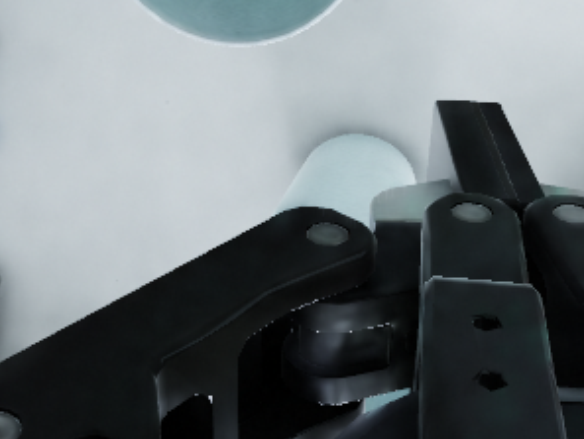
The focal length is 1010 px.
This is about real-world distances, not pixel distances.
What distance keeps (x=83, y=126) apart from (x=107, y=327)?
1.332 ft

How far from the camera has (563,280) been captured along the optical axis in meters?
0.114

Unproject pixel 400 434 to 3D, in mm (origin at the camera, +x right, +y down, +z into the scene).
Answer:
(10, 19, 93)

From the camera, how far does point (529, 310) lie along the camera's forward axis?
3.91 inches

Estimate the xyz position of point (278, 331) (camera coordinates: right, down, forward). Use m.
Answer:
(-0.002, 0.014, 0.131)

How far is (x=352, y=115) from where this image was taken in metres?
0.473

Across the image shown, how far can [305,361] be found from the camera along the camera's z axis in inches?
4.94

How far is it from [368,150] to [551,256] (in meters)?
0.338

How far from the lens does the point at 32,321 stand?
0.561 m

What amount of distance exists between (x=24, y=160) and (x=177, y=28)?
21.3cm

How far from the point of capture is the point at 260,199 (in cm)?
50.2

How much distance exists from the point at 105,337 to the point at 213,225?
41.3 centimetres

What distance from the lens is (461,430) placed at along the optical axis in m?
0.084

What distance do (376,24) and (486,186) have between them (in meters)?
0.324

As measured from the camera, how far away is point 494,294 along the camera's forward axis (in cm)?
10.1

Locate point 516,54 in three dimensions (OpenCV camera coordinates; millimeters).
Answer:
(99, -73, 447)

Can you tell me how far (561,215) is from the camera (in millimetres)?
125
